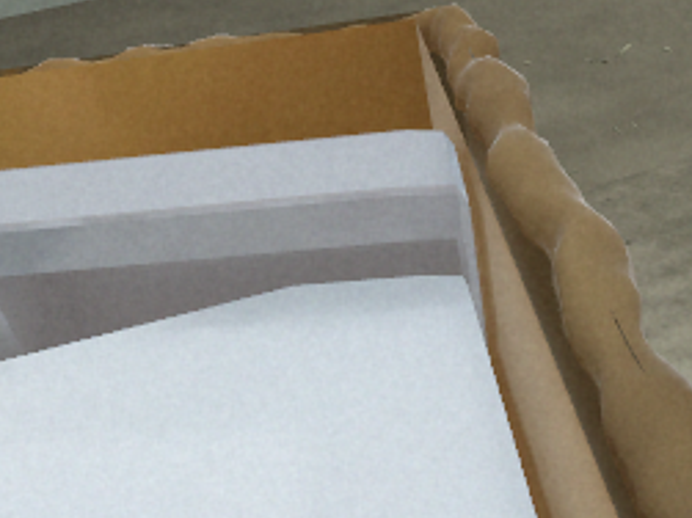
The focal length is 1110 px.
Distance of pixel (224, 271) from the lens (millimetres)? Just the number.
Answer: 190
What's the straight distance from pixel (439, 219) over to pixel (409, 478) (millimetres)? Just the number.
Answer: 39
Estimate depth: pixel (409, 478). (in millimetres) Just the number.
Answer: 137
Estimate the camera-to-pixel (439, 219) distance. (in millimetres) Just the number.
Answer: 157
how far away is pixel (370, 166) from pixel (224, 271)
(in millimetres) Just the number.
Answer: 40
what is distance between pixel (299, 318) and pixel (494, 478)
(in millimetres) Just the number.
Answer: 55
